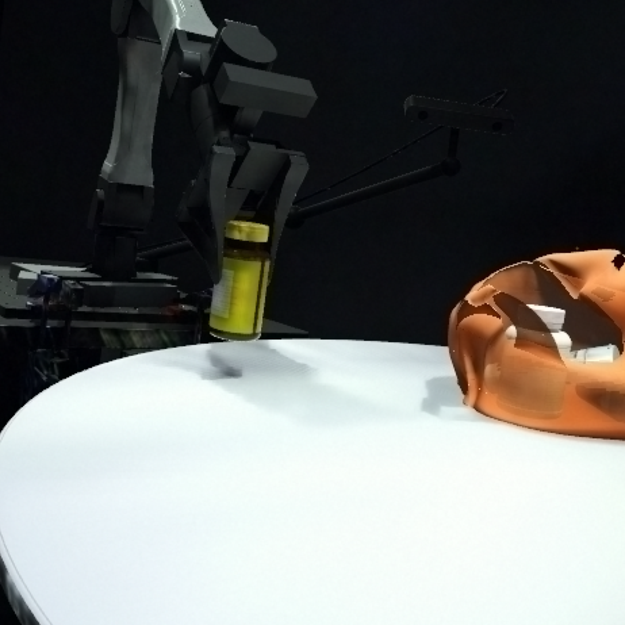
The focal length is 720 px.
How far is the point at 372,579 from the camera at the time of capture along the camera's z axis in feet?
1.084

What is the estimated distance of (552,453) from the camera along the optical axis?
0.561 meters

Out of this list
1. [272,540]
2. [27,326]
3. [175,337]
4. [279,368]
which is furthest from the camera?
[175,337]

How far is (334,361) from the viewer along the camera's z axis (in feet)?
2.658

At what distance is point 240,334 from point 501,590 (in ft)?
1.216

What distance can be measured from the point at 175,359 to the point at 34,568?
0.431 metres

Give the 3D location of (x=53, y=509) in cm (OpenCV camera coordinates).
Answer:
(-12.8, 9.7, 35.5)

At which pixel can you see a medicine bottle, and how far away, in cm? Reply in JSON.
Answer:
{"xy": [250, 265], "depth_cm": 64.9}

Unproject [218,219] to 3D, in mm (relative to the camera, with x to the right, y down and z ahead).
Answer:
(-85, -84, 645)

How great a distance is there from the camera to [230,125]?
2.256 feet

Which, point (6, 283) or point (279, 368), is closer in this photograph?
point (279, 368)

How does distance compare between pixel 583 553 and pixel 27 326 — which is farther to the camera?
pixel 27 326

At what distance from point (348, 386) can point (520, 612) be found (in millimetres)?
387

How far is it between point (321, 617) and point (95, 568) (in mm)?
96

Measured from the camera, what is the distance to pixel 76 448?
44.2 centimetres

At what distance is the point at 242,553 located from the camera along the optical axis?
337mm

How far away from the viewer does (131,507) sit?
369 mm

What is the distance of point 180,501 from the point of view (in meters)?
0.385
